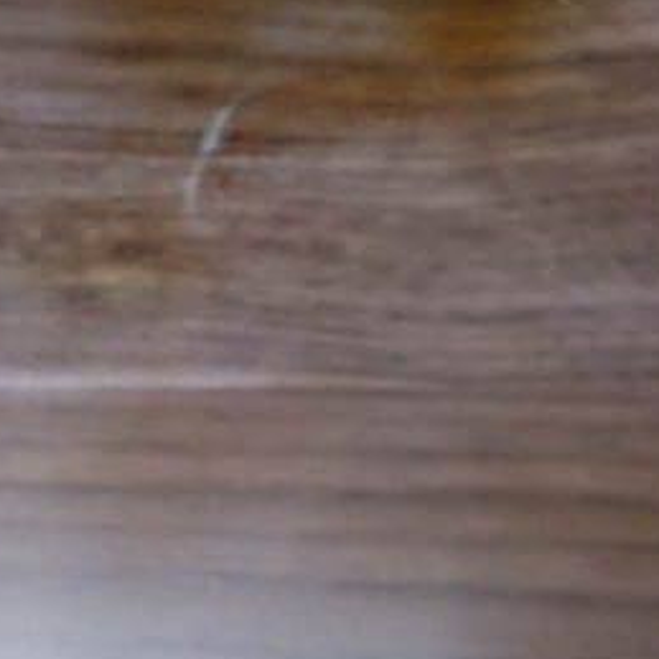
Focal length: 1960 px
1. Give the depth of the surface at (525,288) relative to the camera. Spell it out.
Thirty-two centimetres.
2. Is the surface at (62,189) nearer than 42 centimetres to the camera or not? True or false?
True.
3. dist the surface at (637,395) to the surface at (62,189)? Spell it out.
Ten centimetres.
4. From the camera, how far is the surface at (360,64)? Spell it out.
Thirty-two centimetres.
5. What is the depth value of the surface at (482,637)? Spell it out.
Thirty-one centimetres.
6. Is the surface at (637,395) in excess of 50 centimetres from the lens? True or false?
False.
